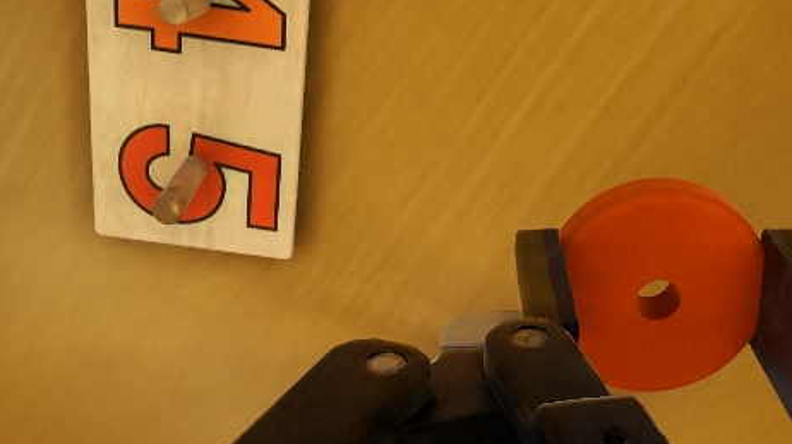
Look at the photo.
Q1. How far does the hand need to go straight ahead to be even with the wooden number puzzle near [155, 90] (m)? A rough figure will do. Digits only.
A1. 0.09

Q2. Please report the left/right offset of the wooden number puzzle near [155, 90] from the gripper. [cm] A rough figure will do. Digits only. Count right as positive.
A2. -11

